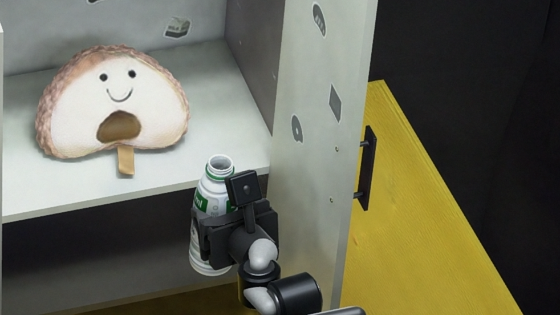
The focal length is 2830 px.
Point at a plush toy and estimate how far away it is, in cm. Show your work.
Location: (101, 76)
Edges: (45, 89), (187, 124)
Size in pixels = √((187 - 45)² + (124 - 89)²) = 146 px
Actual size ≈ 21.2 cm
Depth = focal length · actual size / size in pixels = 2830 · 21.2 / 146 = 410.9 cm
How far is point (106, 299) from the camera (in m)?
4.166
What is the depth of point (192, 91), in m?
4.223
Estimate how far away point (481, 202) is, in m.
5.005
